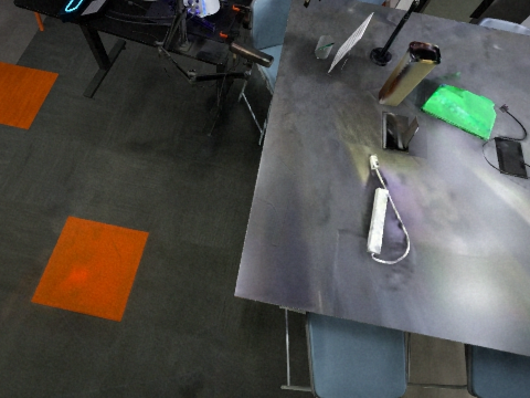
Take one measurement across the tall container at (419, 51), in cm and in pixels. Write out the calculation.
Real span ≈ 13.2 cm
Opposite edges: (409, 50), (440, 55)
Span in the image = √((440 - 409)² + (55 - 50)²) = 31 px
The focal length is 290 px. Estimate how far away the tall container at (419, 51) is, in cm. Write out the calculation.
Distance from the camera = focal length × real span / span in the image = 290 × 13.2 / 31 = 123.5 cm
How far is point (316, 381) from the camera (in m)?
1.352
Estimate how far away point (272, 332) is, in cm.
199.3
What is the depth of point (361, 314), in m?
1.136
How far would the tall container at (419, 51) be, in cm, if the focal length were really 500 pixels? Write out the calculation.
Distance from the camera = focal length × real span / span in the image = 500 × 13.2 / 31 = 212.9 cm
